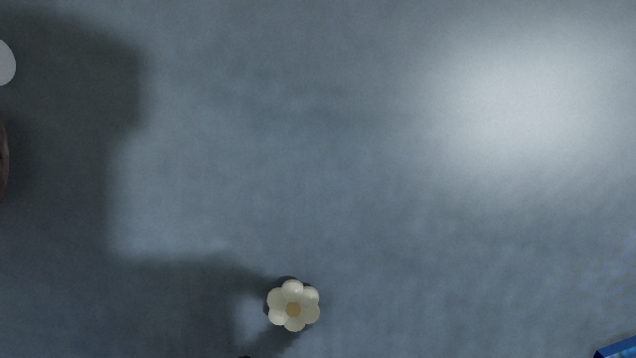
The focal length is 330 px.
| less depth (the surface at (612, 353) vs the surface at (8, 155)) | The surface at (8, 155) |
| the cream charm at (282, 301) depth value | 11.6 cm |
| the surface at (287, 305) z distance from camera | 11.6 cm |
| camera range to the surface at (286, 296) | 11.6 cm |
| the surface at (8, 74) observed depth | 10.0 cm |
